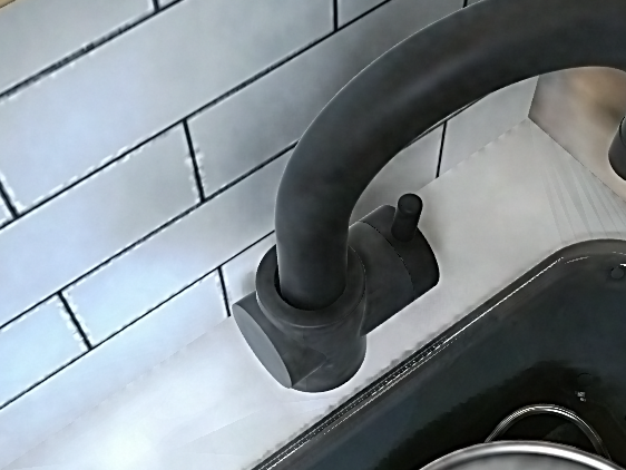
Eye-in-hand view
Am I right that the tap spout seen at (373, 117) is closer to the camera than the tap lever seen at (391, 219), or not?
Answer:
yes
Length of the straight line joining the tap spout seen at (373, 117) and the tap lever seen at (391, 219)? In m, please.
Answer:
0.090 meters
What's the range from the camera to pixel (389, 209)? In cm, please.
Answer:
30.6 centimeters
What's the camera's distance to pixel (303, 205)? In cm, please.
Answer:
23.5 centimeters
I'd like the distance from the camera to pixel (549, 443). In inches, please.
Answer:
12.2 inches
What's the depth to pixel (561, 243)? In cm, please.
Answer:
34.3 centimeters
